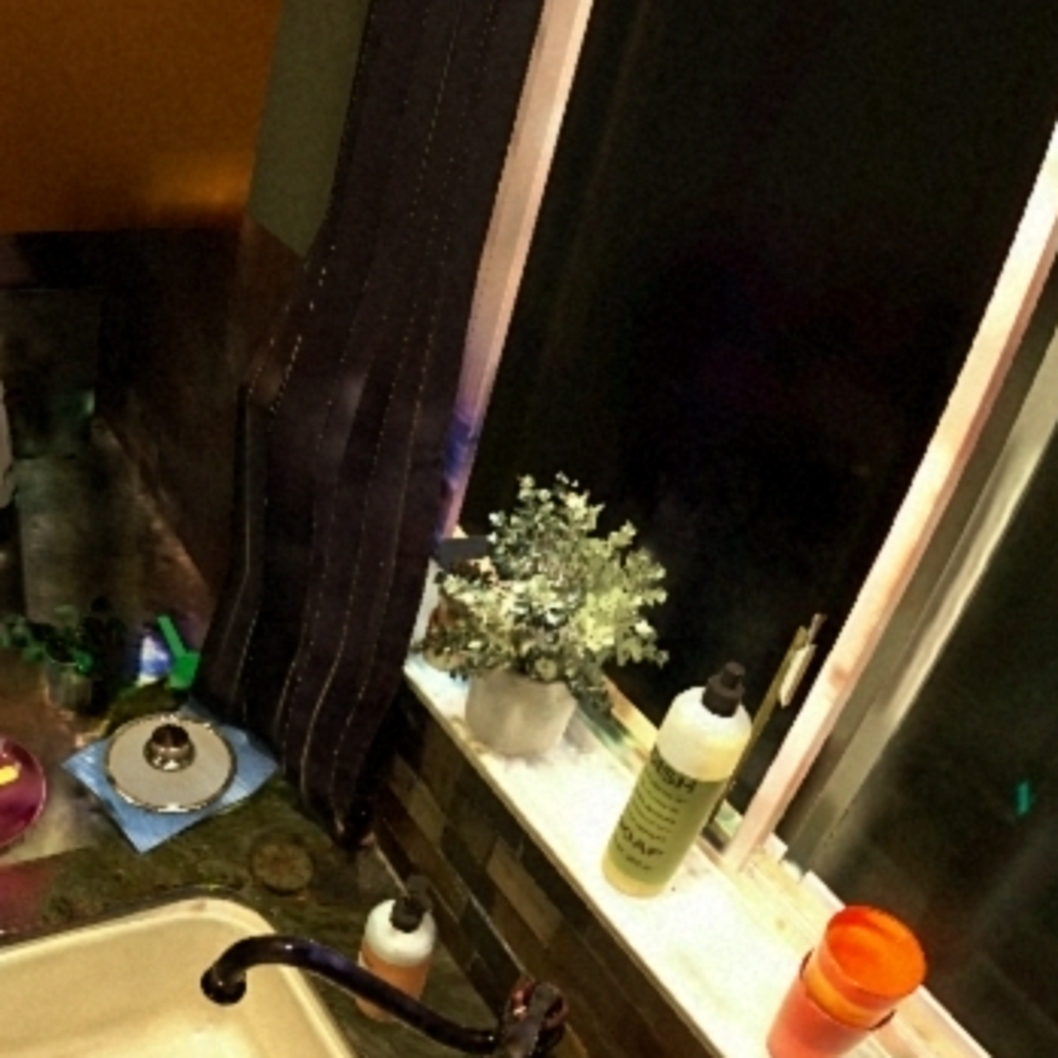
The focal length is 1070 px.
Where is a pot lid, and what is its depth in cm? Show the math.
Location: (202, 755)
Edge pixels: (104, 764), (237, 764)
Size in the image = 237 - 104 = 133 px
True size ~ 15.1 cm
Depth = focal length * true size / size in the image = 1070 * 15.1 / 133 = 121.5 cm
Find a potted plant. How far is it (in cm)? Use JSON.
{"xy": [515, 715], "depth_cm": 88.1}
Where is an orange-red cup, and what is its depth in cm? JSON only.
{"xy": [861, 980], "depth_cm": 67.5}
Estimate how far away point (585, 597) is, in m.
0.875
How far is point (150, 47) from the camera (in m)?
1.044
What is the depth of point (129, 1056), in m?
1.071
